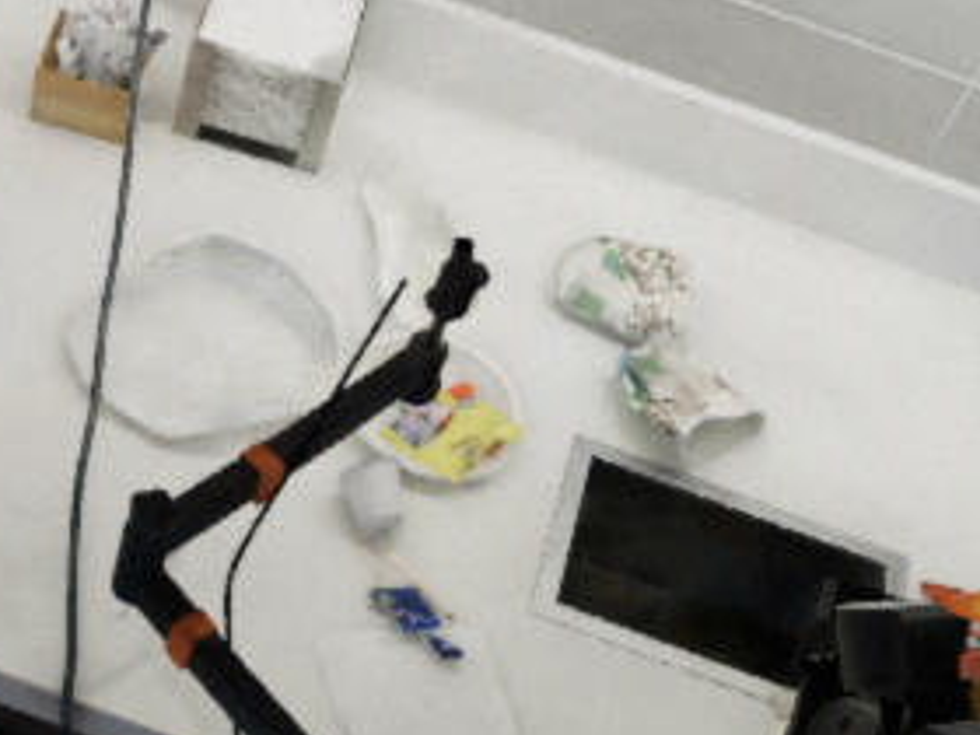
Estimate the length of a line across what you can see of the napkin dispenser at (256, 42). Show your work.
Actual span ≈ 13.7 cm
Opposite edges: (196, 24), (349, 70)
Span in the image = √((349 - 196)² + (70 - 24)²) = 160 px
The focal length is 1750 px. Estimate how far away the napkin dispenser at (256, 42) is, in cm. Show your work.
Distance from the camera = focal length × actual span / span in the image = 1750 × 13.7 / 160 = 149.8 cm
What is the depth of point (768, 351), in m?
1.545
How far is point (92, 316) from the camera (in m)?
1.396
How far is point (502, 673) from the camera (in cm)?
127.3
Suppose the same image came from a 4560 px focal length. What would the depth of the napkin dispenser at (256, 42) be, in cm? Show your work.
Distance from the camera = focal length × actual span / span in the image = 4560 × 13.7 / 160 = 390.4 cm
